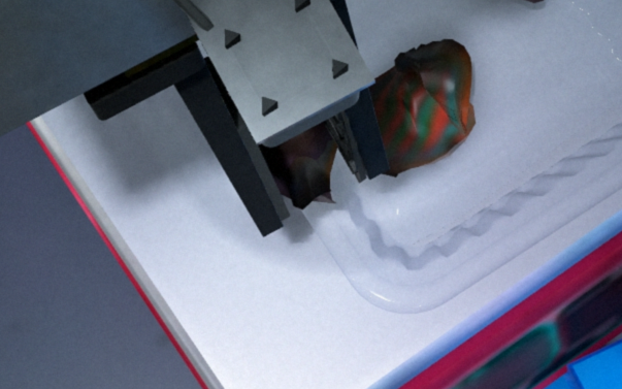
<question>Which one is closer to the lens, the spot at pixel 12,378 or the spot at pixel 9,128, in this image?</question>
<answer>the spot at pixel 9,128</answer>
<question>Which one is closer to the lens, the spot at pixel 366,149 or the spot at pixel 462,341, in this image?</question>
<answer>the spot at pixel 366,149</answer>
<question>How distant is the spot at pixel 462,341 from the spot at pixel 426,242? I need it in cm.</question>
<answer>3.3 centimetres</answer>
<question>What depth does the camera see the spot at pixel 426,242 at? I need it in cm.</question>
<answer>39.5 centimetres</answer>
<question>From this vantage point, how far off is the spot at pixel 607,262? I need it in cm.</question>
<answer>42.7 centimetres</answer>
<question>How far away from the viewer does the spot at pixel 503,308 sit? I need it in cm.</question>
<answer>39.1 centimetres</answer>
